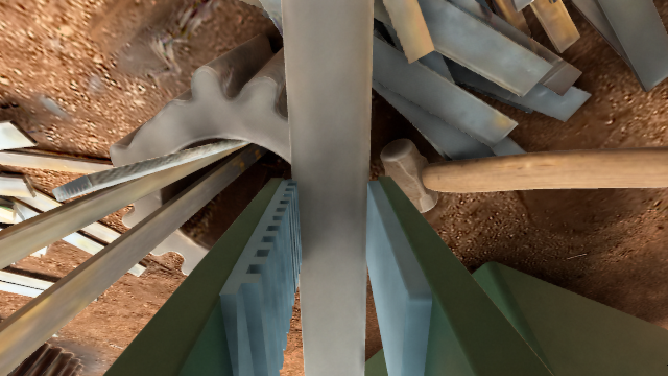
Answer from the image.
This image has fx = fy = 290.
Q1. Which is more close to camera, pixel (481,0) or the long narrow bar at (334,177)? Answer in JSON.
A1. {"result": "long narrow bar at (334,177)"}

Q2. dist pixel (273,120) to the hammer at (406,166), in cm? Answer in JSON.
A2. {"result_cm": 17.5}

Q3. Give me the depth of the hammer at (406,166). Answer in cm. Answer in JSON.
A3. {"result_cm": 31.1}

Q4. I want to know how far pixel (98,326) is from the camera. Answer in cm. Answer in JSON.
A4. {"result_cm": 59.9}

Q5. Determine whether pixel (439,39) or pixel (138,44) is closer to the camera. Answer in JSON.
A5. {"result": "pixel (439,39)"}

Q6. Need depth of the flat metal bar at (412,87) from the camera. Answer in cm. Answer in JSON.
A6. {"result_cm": 26.3}

Q7. Need depth of pixel (18,109) from the camera. Answer in cm. Answer in JSON.
A7. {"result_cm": 33.1}

